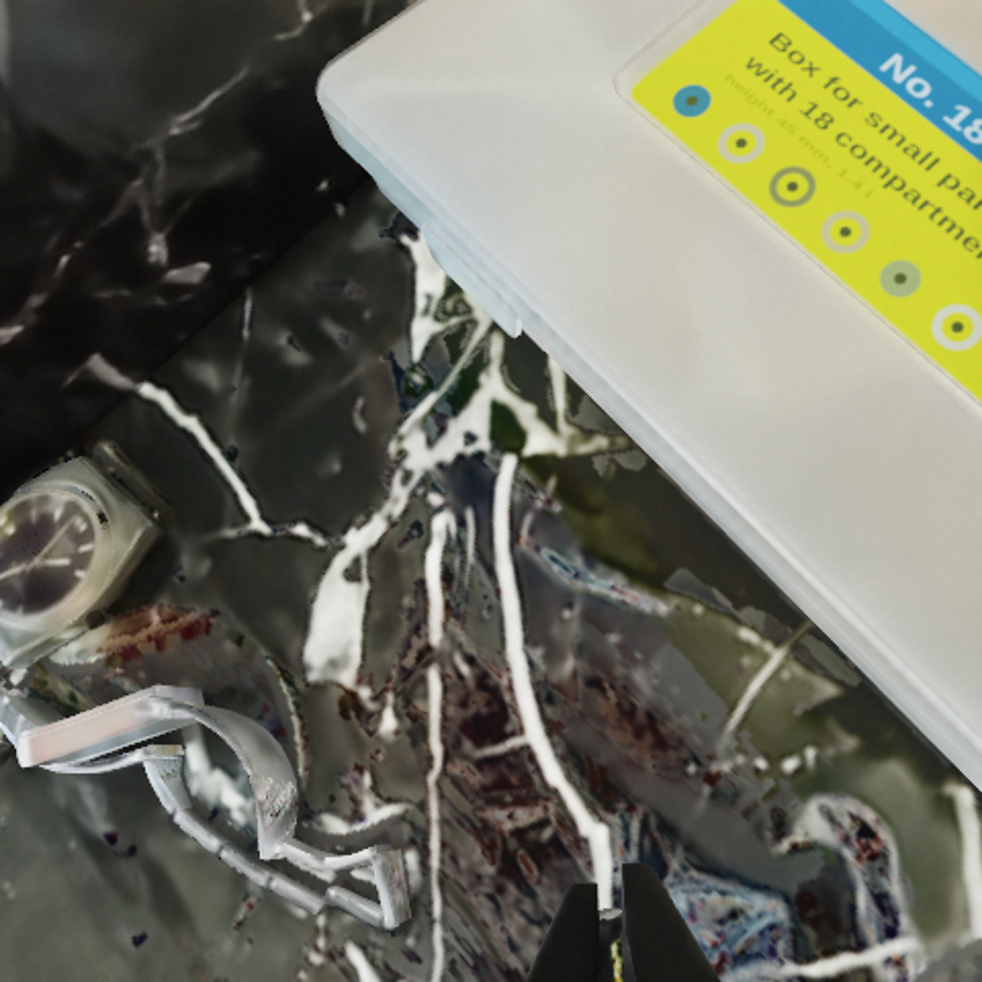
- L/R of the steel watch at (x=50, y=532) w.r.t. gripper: Left.
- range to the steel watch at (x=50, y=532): 226 millimetres.
